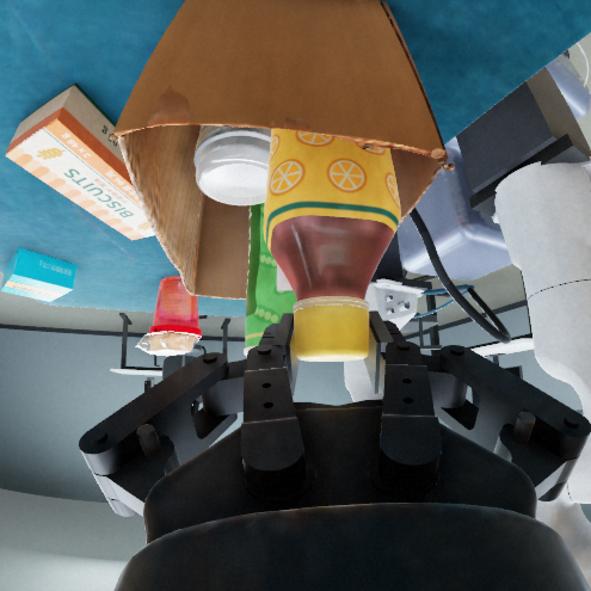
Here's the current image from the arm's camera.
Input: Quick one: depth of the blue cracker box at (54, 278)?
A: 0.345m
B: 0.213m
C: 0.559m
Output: C
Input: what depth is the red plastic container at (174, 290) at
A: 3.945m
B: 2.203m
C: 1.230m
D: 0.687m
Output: D
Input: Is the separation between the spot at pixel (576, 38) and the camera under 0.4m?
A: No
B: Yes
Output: B
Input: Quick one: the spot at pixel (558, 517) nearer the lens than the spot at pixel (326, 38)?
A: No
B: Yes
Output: A
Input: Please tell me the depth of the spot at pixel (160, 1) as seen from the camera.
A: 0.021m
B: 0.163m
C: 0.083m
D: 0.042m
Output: B
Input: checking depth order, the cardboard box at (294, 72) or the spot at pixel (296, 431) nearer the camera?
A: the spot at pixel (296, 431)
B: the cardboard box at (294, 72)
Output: A
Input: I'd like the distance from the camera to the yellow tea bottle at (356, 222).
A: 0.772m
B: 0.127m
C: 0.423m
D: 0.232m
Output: B
